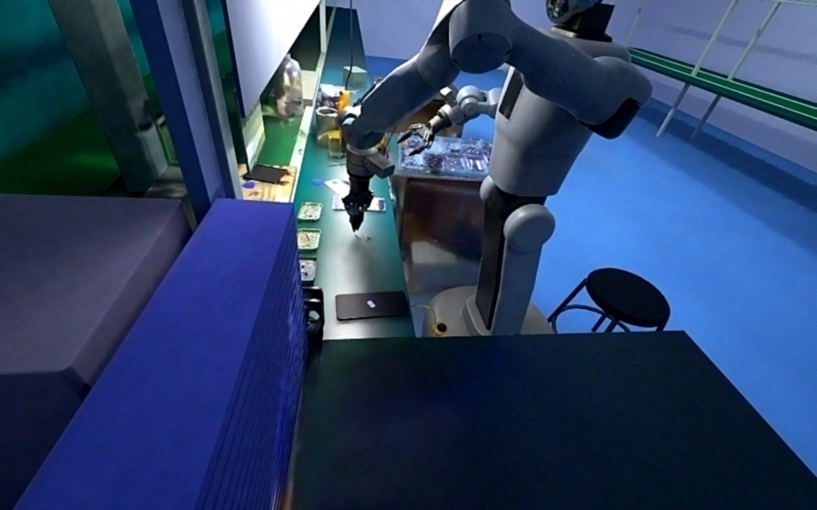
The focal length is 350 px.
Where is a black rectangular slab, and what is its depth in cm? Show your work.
Location: (359, 311)
Edges: (335, 307), (407, 303)
Size in pixels = √((407 − 335)² + (307 − 303)²) = 72 px
True size ≈ 16.4 cm
Distance = focal length × true size / size in pixels = 350 × 16.4 / 72 = 79.7 cm
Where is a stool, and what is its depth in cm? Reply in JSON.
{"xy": [623, 300], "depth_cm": 139.2}
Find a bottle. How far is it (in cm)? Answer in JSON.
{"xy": [290, 74], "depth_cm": 159.6}
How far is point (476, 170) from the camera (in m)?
1.467
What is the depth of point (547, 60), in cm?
54.9
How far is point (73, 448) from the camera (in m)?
0.240
